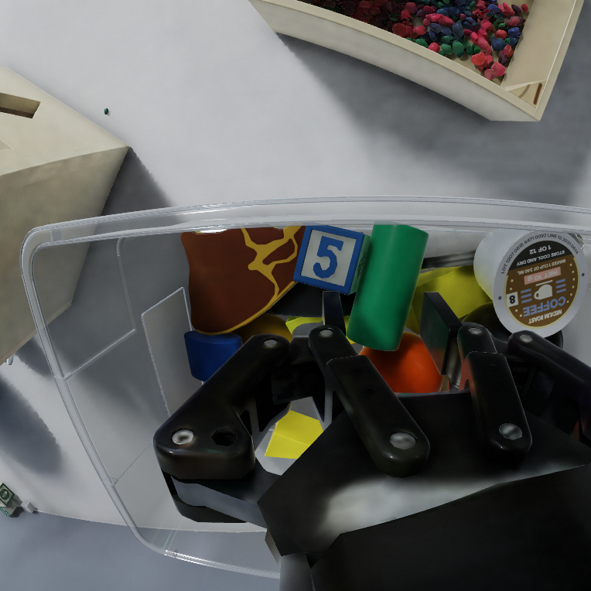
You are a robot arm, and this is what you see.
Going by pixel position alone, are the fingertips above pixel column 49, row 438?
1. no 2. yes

2

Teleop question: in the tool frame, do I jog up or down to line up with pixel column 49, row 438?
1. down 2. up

1

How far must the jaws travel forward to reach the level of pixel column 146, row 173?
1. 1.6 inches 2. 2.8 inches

2

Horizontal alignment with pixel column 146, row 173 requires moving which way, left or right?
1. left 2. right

1

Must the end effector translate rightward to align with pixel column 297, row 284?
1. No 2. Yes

1

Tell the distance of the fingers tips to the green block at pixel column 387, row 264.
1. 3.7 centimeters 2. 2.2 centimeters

2

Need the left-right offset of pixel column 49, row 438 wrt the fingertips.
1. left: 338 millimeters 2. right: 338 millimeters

1

